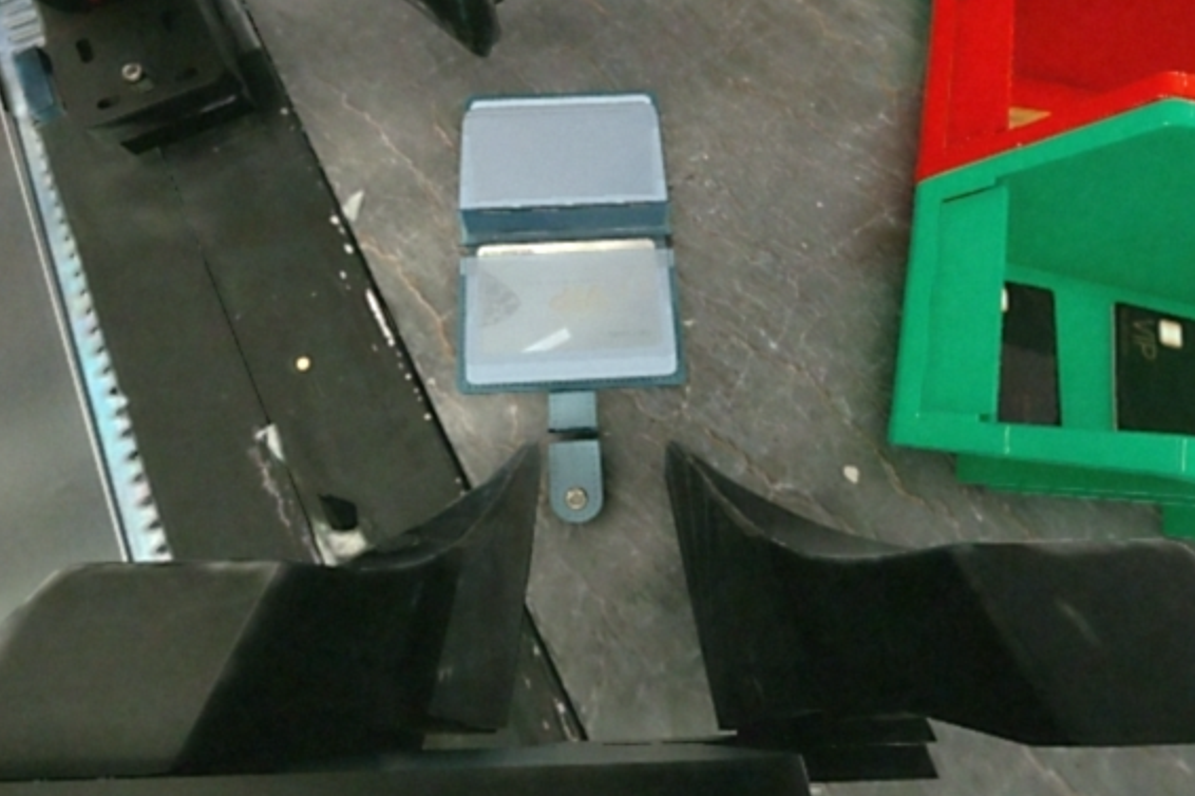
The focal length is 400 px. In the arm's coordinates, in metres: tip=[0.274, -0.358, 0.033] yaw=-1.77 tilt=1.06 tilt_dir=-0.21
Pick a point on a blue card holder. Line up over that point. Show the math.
Blue card holder: at (611, 315)
Going straight down, the gripper lands at: (598, 443)
Error right in the image ≈ 0.008 m
Error up in the image ≈ 0.059 m
Image right, in the arm's axes = (cos(yaw), sin(yaw)) = (cos(-1.77), sin(-1.77)) = (-0.198, -0.980)
Image up, in the arm's axes = (-sin(yaw), cos(yaw)) = (0.980, -0.198)
Move = error right * image right + error up * image up = 0.008 * (-0.198, -0.980) + 0.059 * (0.980, -0.198) = (0.056, -0.020) m
Target = tip + move = (0.274, -0.358) + (0.056, -0.020) = (0.330, -0.378) m
Length of the move = sqrt(0.056^2 + (-0.020)^2) = 0.059 m
Lined up before the move (within 0.02 m)? 0.059 >= 0.02, so no
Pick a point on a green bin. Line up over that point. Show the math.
Green bin: at (1191, 197)
Going straight down, the gripper lands at: (598, 443)
Error right in the image ≈ 0.217 m
Error up in the image ≈ 0.078 m
Image right, in the arm's axes = (cos(yaw), sin(yaw)) = (cos(-1.77), sin(-1.77)) = (-0.198, -0.980)
Image up, in the arm's axes = (-sin(yaw), cos(yaw)) = (0.980, -0.198)
Move = error right * image right + error up * image up = 0.217 * (-0.198, -0.980) + 0.078 * (0.980, -0.198) = (0.033, -0.228) m
Target = tip + move = (0.274, -0.358) + (0.033, -0.228) = (0.307, -0.586) m
Length of the move = sqrt(0.033^2 + (-0.228)^2) = 0.230 m
Lined up before the move (within 0.02 m)? 0.230 >= 0.02, so no
